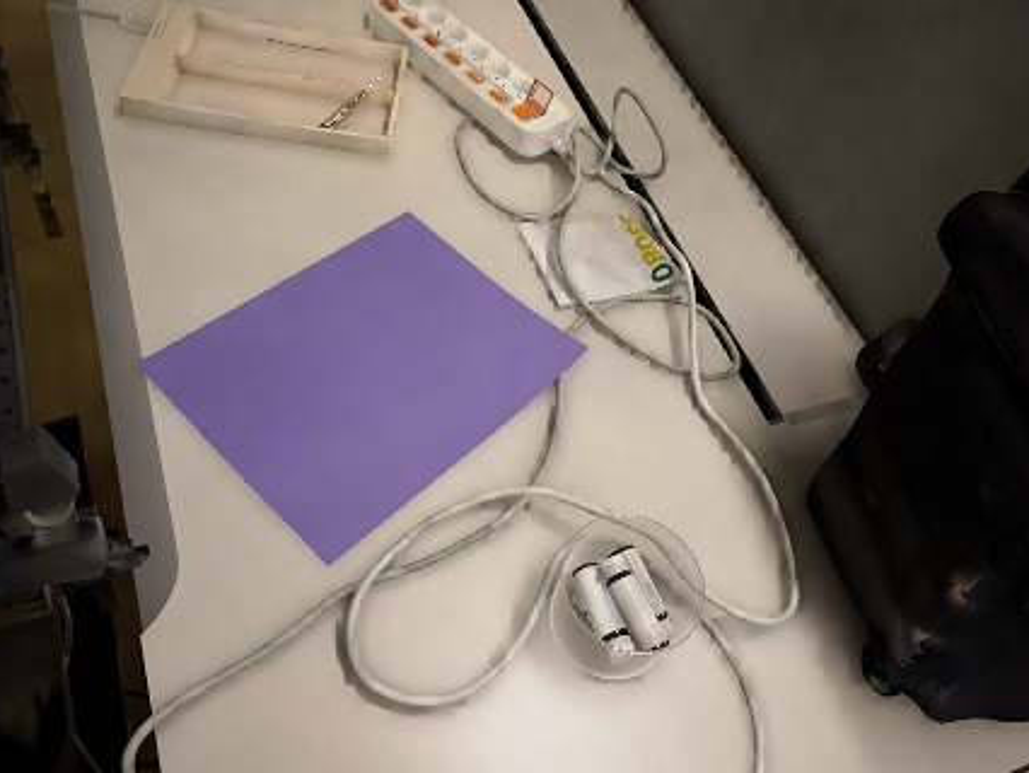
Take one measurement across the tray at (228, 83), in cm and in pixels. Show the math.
Actual size ≈ 28.5 cm
Edge pixels: (138, 58), (400, 102)
Size in pixels = √((400 - 138)² + (102 - 58)²) = 266 px
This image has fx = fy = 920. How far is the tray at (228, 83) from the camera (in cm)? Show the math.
Distance = focal length × actual size / size in pixels = 920 × 28.5 / 266 = 98.6 cm
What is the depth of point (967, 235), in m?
0.652
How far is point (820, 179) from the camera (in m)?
1.030
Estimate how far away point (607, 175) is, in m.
1.087
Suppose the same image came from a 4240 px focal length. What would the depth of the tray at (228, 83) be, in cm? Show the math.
Distance = focal length × actual size / size in pixels = 4240 × 28.5 / 266 = 454.3 cm
